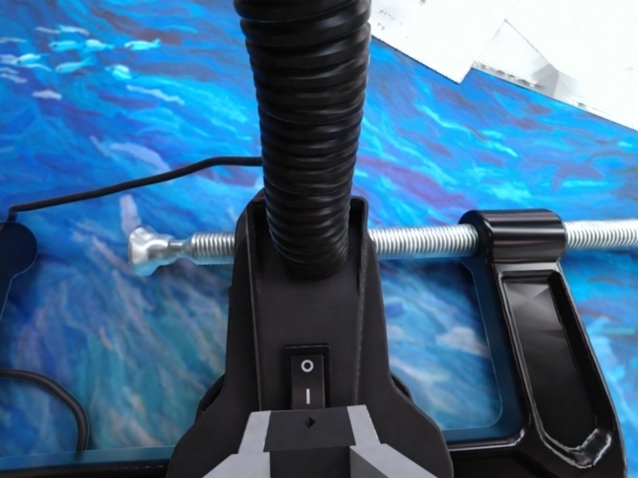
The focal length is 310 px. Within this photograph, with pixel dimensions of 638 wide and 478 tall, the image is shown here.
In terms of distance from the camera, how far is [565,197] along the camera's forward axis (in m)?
0.179

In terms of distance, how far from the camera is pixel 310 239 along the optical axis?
2.82 inches

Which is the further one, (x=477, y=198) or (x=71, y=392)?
(x=477, y=198)

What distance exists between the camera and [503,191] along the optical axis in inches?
7.00

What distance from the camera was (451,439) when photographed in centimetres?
12.1

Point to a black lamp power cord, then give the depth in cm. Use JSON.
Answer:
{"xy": [246, 162], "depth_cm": 10.7}

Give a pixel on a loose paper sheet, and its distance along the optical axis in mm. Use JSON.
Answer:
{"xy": [637, 104], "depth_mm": 196}

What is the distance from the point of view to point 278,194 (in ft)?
0.215

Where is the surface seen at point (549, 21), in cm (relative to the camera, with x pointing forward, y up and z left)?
(20.9, 15.5, -16.3)

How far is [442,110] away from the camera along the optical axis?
19.0cm

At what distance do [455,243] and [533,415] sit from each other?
7.2 centimetres

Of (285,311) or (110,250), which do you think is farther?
(110,250)

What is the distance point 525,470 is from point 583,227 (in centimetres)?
10.9

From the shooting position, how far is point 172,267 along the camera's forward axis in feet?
0.525

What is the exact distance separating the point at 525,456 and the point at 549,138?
0.173 meters

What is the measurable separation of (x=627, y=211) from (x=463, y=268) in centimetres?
10.8

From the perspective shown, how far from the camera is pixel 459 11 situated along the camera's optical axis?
0.207 metres

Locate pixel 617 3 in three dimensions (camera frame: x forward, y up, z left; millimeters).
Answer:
(216, 174, -219)

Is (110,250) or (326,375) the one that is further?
(110,250)
